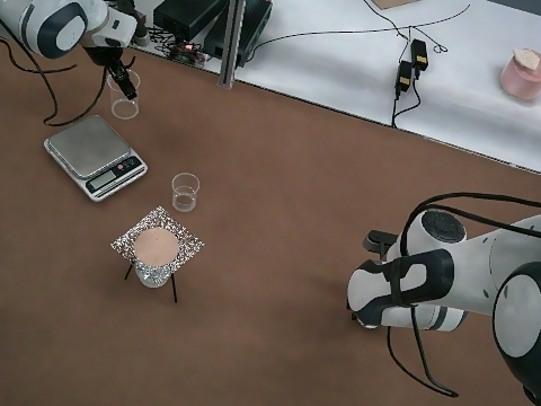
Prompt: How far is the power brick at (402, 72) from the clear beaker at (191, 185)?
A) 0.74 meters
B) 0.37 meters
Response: A

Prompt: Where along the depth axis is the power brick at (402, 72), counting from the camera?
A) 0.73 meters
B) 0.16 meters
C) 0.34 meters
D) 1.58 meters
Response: D

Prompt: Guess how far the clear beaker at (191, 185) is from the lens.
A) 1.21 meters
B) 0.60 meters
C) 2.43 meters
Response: A

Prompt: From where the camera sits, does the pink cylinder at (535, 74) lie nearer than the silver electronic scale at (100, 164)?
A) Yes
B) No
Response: B

